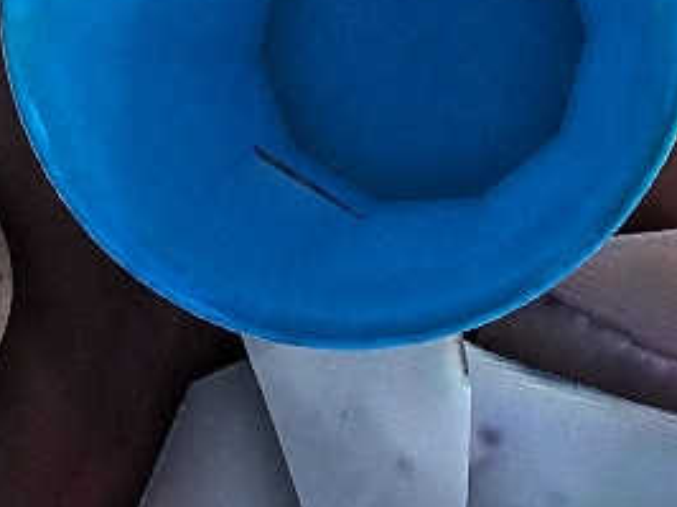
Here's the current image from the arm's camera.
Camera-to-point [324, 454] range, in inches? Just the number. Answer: 11.3
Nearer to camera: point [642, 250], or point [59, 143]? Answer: point [59, 143]
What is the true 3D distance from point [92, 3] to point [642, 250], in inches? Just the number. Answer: 3.9
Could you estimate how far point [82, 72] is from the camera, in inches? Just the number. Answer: 8.7
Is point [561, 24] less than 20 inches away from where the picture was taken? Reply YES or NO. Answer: YES
